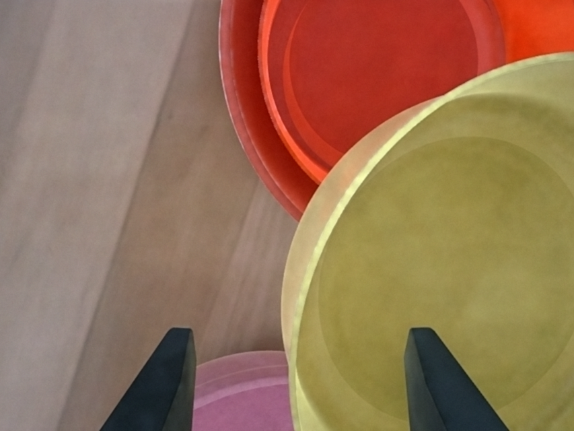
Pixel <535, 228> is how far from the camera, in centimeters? 17.6 cm
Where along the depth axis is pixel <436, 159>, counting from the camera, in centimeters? 16.5 cm
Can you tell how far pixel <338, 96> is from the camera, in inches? 10.2 in
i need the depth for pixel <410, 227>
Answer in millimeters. 166 mm
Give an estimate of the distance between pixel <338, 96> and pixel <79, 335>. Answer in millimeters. 144 mm
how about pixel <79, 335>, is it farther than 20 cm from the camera yes
